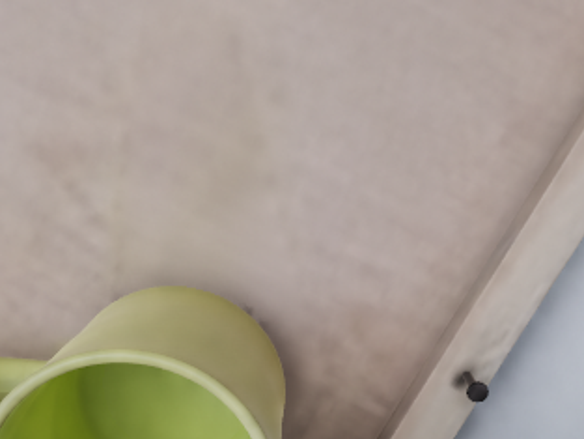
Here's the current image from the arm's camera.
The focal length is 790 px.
the surface at (x=338, y=230) ↔ the surface at (x=478, y=370) distance	70 millimetres
the surface at (x=536, y=170) depth from viewpoint	281 millimetres
measured depth of the surface at (x=448, y=284)	286 millimetres
the surface at (x=478, y=370) depth (from camera)	274 millimetres
lens-to-surface at (x=84, y=12) distance	277 millimetres
